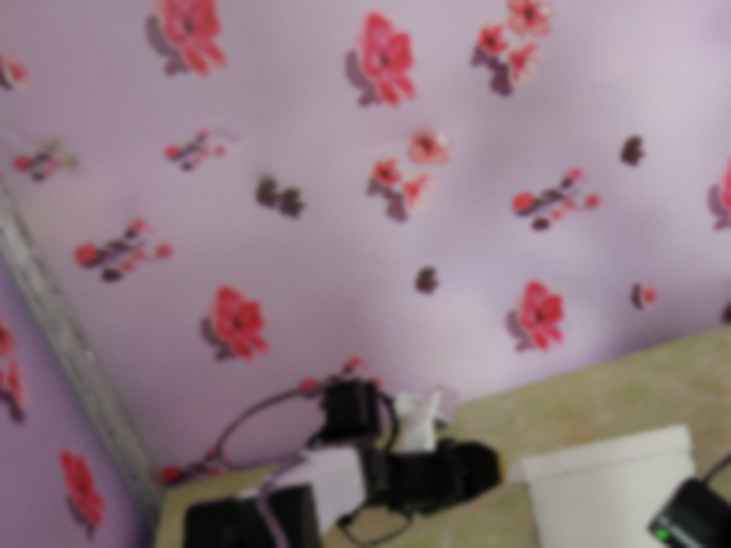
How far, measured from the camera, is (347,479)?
0.864 meters

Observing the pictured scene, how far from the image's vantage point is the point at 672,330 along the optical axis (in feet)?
4.538

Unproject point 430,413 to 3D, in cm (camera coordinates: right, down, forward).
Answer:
(7.3, 15.0, 104.3)

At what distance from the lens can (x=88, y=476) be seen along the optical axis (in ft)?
4.352

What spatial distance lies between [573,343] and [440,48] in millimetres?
492

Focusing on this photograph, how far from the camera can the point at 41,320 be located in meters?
1.288

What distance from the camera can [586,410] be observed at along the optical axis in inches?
52.27

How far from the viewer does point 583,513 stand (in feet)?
3.493

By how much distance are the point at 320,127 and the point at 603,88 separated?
0.366 metres

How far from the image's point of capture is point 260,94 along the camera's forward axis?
1.187m

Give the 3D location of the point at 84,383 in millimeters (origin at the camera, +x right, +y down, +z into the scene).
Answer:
(-367, 143, 1349)

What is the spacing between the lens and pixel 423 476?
39.69 inches

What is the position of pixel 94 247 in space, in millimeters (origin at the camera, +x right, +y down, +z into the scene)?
(-339, -37, 1279)

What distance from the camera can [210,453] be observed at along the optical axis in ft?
4.752
